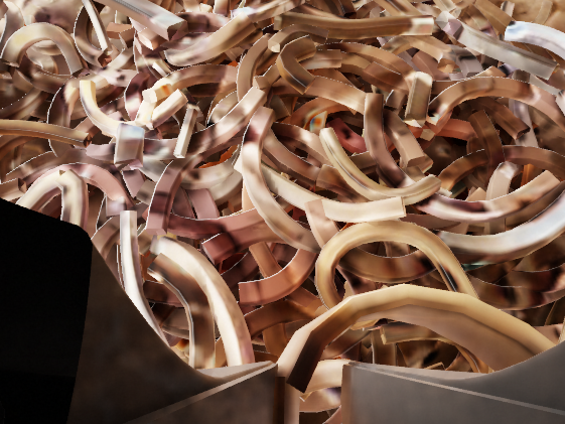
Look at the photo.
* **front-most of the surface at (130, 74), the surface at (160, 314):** The surface at (160, 314)
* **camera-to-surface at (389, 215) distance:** 199 mm
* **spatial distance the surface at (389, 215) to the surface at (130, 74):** 181 mm
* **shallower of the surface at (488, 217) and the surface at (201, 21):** The surface at (488, 217)
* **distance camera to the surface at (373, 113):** 238 mm
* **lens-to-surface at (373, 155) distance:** 232 mm
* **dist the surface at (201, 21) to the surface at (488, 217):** 183 mm
